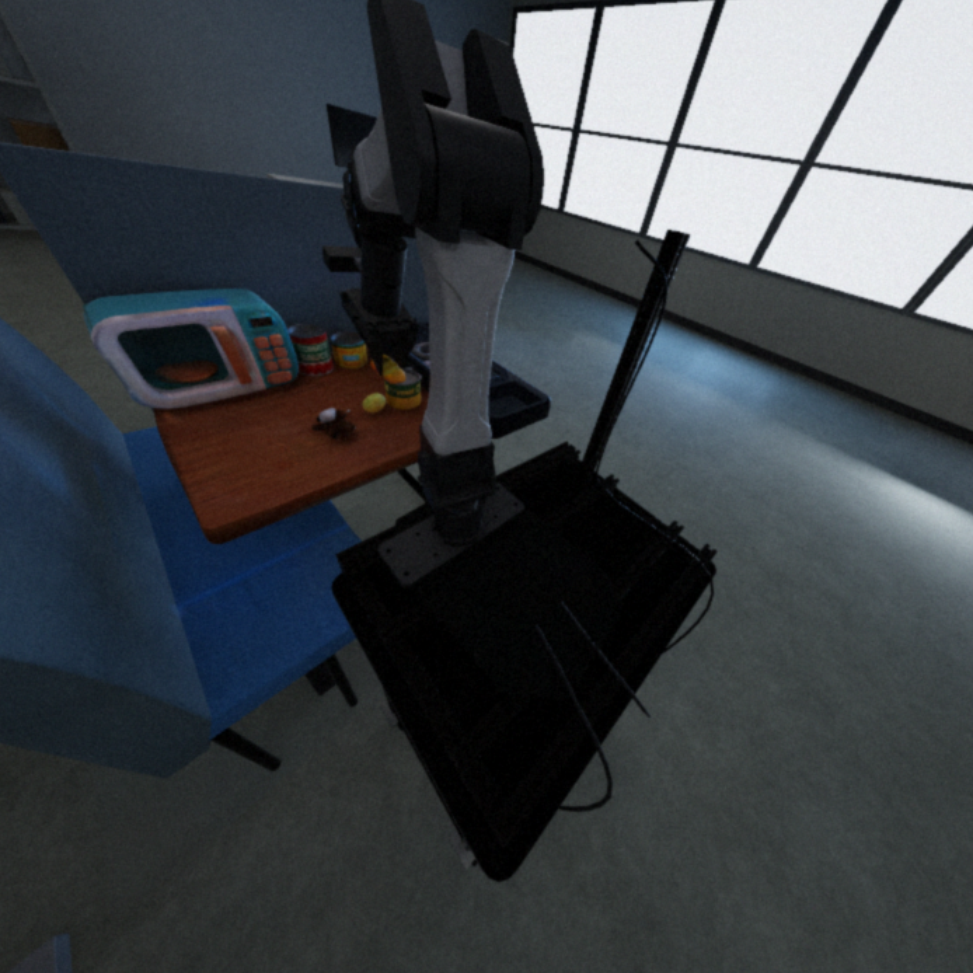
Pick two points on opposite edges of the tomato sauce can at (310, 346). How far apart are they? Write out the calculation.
Actual size ~ 10.4 cm
Endpoints: (305, 325), (318, 375)
Size in pixels = sqrt((318 - 305)**2 + (375 - 325)**2) = 52 px
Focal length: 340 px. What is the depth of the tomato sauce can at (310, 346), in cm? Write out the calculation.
Distance from the camera = focal length * actual size / size in pixels = 340 * 10.4 / 52 = 68.0 cm
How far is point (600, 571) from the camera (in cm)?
46.3
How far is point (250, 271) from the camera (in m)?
0.614
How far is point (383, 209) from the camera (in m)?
0.380
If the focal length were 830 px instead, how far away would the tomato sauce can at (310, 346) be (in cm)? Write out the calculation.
Distance from the camera = focal length * actual size / size in pixels = 830 * 10.4 / 52 = 166.0 cm
